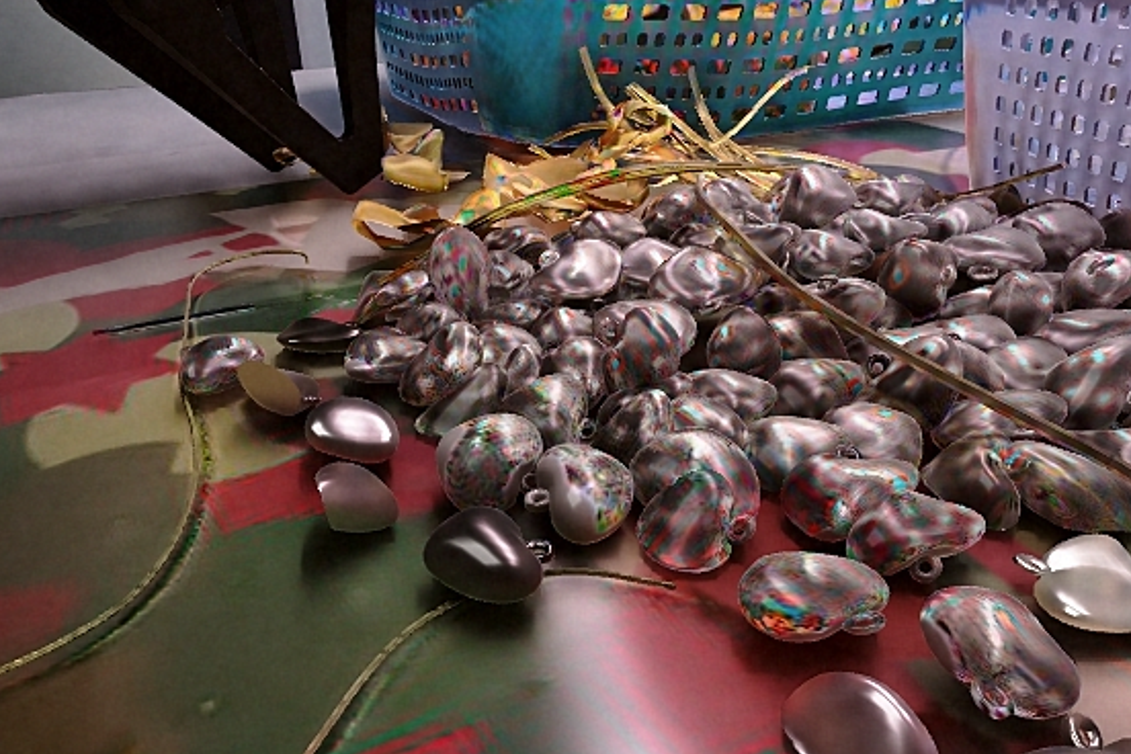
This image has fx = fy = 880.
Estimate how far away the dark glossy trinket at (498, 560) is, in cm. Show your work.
Real span ≈ 1.4 cm
Edges: (436, 529), (540, 581)
Span in the image = √((540 − 436)² + (581 − 529)²) = 116 px
Depth = focal length × real span / span in the image = 880 × 1.4 / 116 = 10.6 cm
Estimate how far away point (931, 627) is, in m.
0.089
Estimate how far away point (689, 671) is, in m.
0.096
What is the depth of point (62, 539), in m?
0.121
